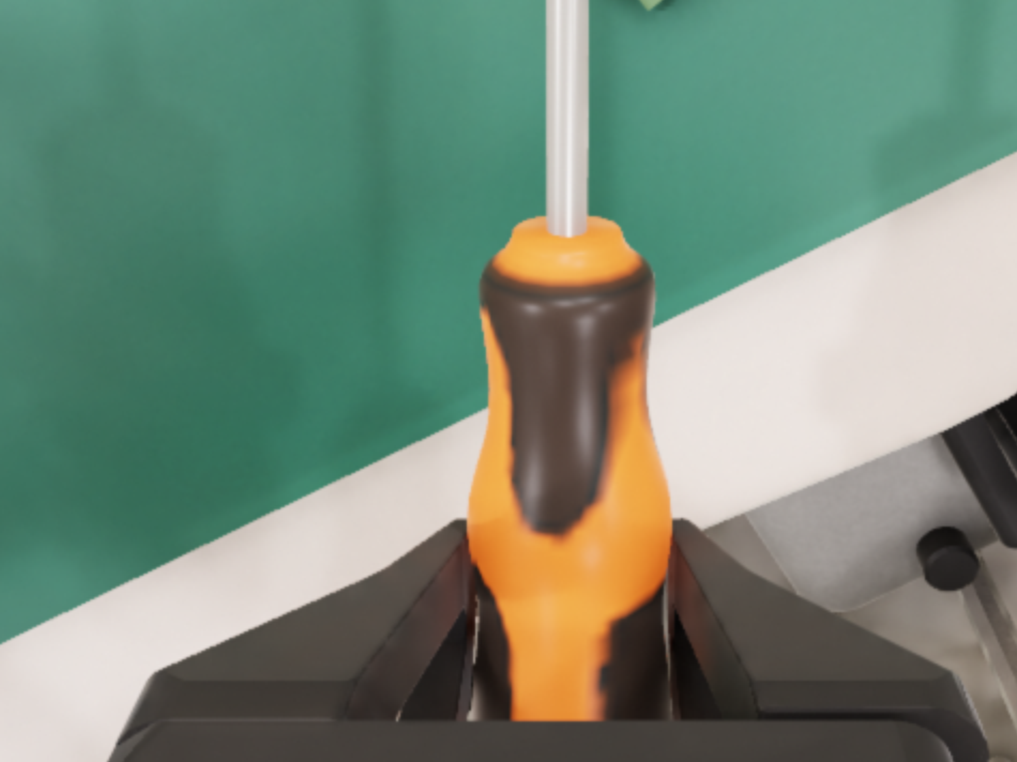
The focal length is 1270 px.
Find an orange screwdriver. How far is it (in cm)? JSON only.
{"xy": [602, 634], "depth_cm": 16.7}
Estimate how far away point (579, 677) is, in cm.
16.8
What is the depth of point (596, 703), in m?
0.170
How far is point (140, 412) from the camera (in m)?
0.251
